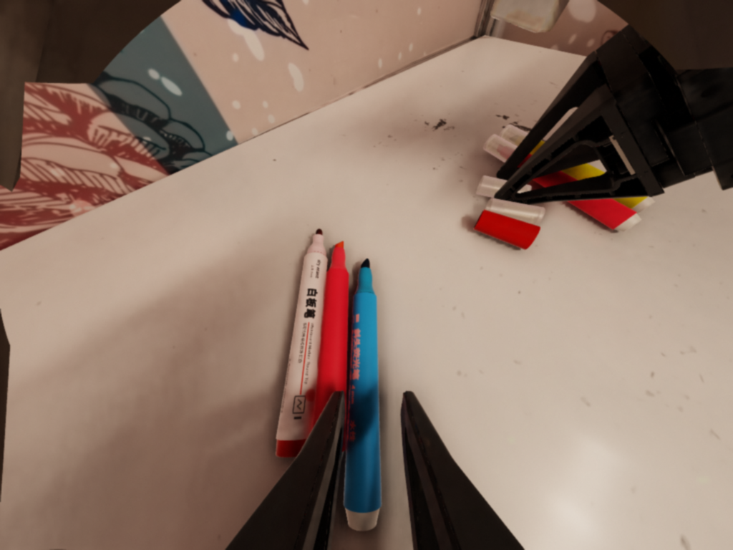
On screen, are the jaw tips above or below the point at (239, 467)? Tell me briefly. The jaw tips appear above the point at (239, 467) in the shot.
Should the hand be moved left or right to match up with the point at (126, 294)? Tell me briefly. Hmm, left.
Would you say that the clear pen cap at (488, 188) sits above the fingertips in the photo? Yes.
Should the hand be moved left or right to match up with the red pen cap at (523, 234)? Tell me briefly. Hmm, right.
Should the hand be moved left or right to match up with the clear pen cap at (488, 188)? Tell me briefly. Hmm, right.
